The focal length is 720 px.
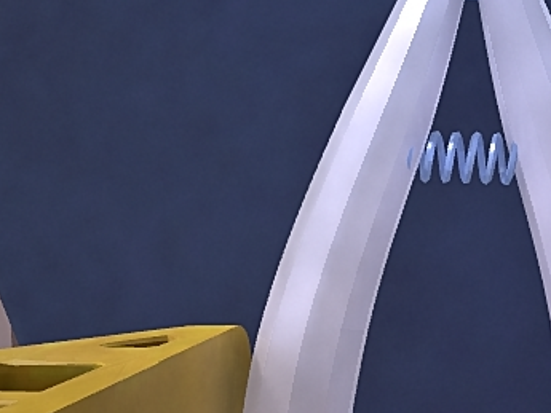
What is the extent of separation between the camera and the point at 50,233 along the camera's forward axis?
0.165 metres

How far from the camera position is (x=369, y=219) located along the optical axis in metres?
0.076

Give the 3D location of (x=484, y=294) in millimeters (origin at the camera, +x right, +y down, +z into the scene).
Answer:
(39, 17, 130)

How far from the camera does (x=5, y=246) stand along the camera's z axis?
16.8 cm

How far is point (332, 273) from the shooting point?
0.250 feet

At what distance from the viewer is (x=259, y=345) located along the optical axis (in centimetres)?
8.0

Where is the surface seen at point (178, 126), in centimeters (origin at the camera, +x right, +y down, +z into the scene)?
(-1.8, -1.6, 15.8)

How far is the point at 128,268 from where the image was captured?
0.157 metres

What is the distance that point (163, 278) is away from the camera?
15.4cm

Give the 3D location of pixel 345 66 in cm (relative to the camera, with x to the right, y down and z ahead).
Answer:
(1.5, -2.8, 14.7)

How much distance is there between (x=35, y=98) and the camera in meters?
0.170

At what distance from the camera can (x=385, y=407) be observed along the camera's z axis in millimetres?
134
